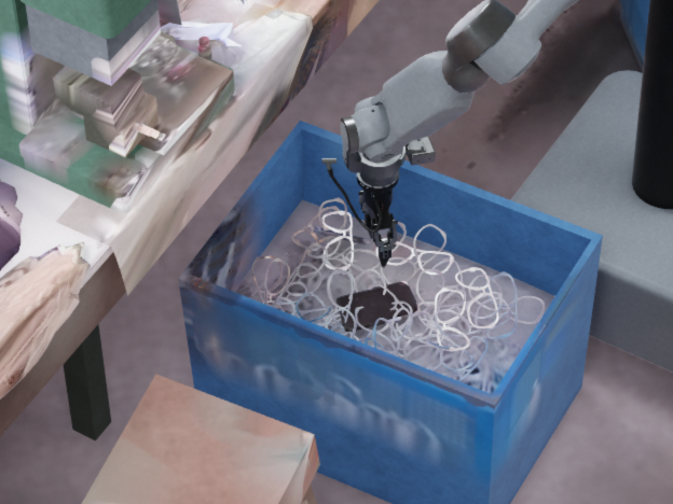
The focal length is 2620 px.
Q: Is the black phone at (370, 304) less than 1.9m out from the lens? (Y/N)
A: N
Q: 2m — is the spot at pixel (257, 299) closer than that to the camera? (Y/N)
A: N
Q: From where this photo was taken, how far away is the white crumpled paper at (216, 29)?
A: roughly 4.2m
